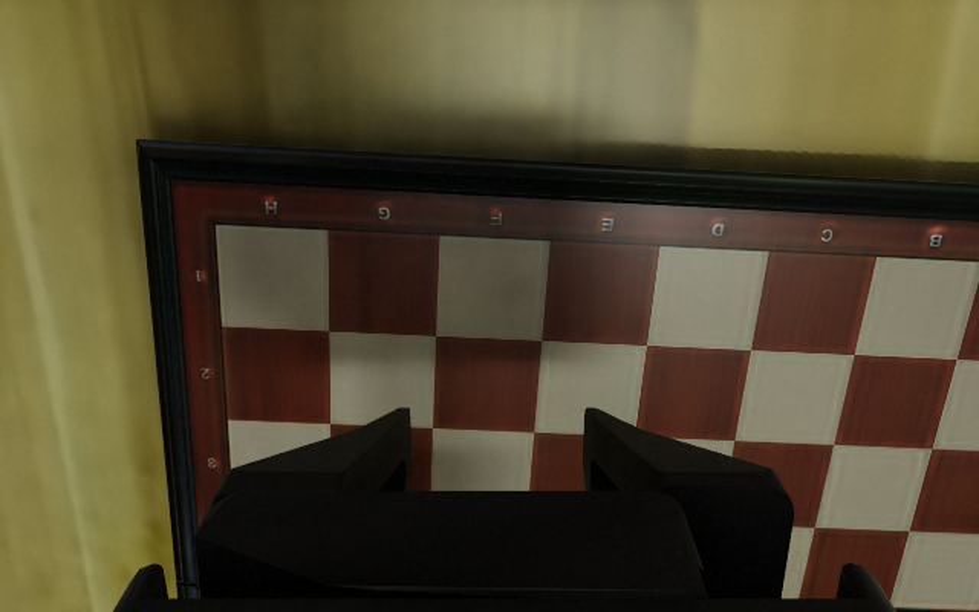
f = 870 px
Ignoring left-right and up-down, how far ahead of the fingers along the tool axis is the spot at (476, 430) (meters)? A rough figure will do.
0.08 m.
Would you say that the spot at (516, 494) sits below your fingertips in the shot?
Yep.
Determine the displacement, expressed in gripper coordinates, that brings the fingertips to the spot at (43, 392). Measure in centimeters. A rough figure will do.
Left 17 cm, down 4 cm, forward 10 cm.
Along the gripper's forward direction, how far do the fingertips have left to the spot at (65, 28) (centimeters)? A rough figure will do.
10 cm.
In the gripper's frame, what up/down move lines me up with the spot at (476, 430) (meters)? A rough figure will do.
Down 0.05 m.
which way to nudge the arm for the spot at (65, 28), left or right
Left.
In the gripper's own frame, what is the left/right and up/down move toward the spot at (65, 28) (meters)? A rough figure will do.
Left 0.14 m, up 0.08 m.
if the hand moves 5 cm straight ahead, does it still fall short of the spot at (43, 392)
Yep.
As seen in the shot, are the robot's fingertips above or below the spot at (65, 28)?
Below.
